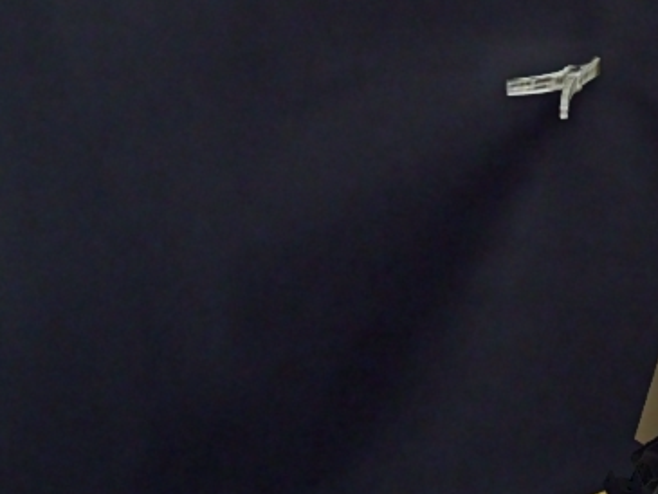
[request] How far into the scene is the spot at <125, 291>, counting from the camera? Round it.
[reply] The camera is separated from the spot at <125, 291> by 2.8 metres.
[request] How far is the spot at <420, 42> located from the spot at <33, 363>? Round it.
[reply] The real-world distance between the spot at <420, 42> and the spot at <33, 363> is approximately 0.6 metres.
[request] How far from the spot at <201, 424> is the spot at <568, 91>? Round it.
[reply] Measured in 3D, the distance from the spot at <568, 91> to the spot at <201, 424> is 0.7 metres.
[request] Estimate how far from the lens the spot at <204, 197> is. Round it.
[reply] The distance between the lens and the spot at <204, 197> is 2.8 metres.
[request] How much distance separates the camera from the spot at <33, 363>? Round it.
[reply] From the viewpoint of this photo, the spot at <33, 363> is 2.8 metres away.
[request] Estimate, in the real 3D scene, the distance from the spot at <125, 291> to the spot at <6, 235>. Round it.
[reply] The spot at <125, 291> and the spot at <6, 235> sit about 0.2 metres from each other.
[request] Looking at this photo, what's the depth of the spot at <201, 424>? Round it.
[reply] The spot at <201, 424> appears at a camera distance of 3.0 metres.
